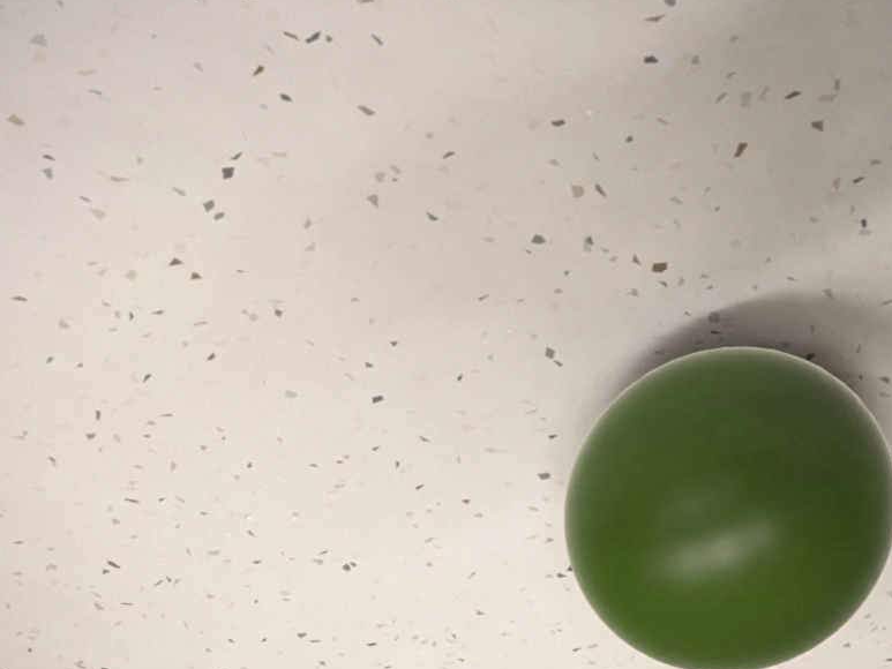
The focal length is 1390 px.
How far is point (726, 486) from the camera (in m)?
0.231
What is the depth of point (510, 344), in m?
0.267
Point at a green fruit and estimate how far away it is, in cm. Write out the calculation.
Location: (706, 559)
Edges: (611, 630), (851, 390)
Size in pixels = √((851 - 611)² + (630 - 390)²) = 339 px
Actual size ≈ 6.1 cm
Depth = focal length · actual size / size in pixels = 1390 · 6.1 / 339 = 25.0 cm
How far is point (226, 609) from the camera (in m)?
0.325
